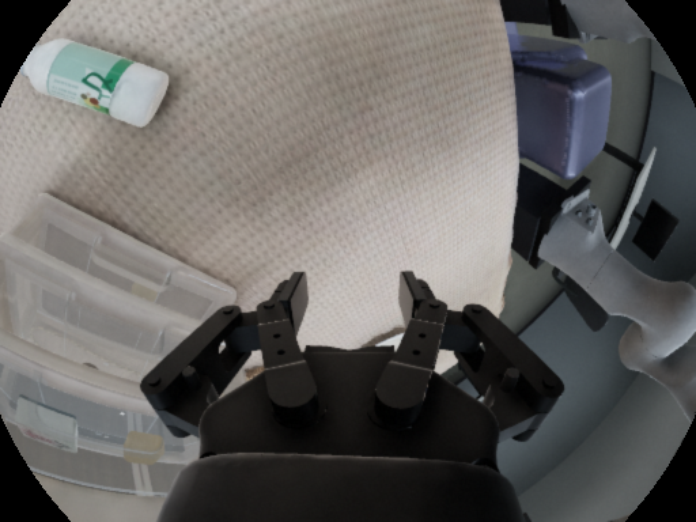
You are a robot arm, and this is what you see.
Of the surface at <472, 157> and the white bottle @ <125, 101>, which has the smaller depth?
The white bottle @ <125, 101>.
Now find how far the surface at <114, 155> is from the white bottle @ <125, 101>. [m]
0.060 m.
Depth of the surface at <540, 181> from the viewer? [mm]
476 mm.
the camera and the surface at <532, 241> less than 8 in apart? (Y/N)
N.
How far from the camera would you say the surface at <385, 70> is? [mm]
166 mm.
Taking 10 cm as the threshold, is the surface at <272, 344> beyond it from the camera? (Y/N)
N.
